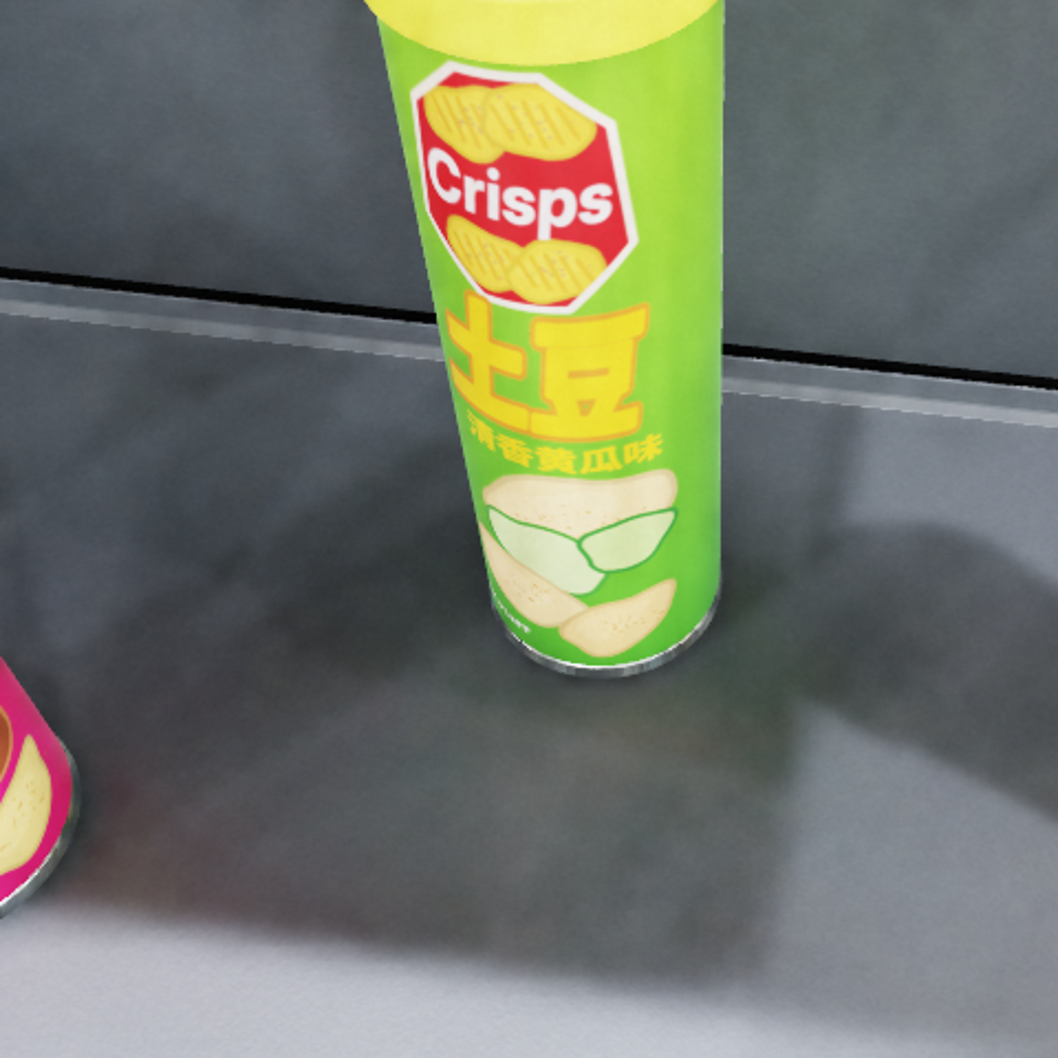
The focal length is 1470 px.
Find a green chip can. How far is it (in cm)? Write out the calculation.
Position in the image: (624, 353)
Endpoints: (443, 350), (720, 336)
Size in pixels = sqrt((720 - 443)^2 + (350 - 336)^2) = 277 px
Real size: about 6.4 cm
Depth = focal length * real size / size in pixels = 1470 * 6.4 / 277 = 34.0 cm
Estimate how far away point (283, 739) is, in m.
0.402
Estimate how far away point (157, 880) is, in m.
0.377
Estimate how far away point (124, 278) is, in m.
0.497
